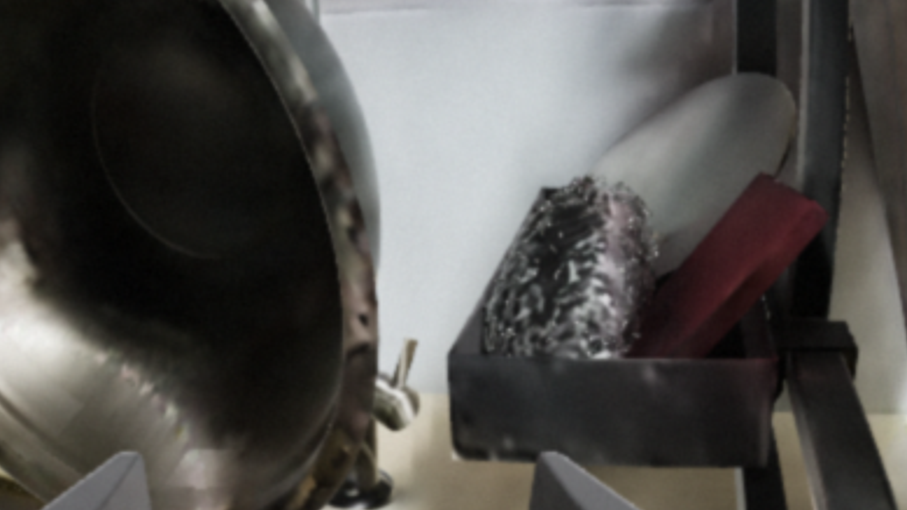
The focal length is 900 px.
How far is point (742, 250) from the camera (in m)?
0.25
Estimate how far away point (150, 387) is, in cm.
21.7
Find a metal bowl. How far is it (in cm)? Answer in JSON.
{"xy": [94, 255], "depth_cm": 23.2}
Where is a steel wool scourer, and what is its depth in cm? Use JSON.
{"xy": [565, 261], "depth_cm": 27.7}
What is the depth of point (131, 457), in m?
0.10
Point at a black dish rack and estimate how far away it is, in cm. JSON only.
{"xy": [821, 143], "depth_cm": 24.8}
